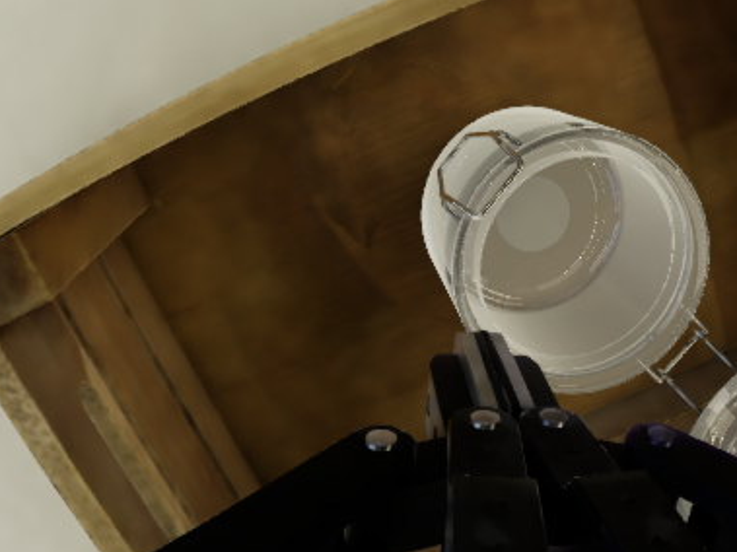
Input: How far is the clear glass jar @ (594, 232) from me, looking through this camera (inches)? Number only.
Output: 12.6
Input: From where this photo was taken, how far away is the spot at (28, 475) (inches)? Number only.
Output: 14.0
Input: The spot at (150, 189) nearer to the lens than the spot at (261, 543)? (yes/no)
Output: no
